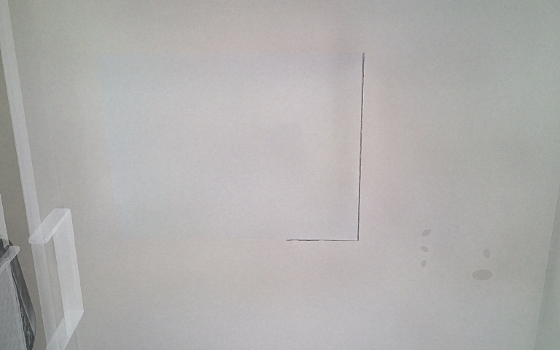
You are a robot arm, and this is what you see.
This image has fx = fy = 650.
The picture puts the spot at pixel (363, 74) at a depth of seven centimetres.
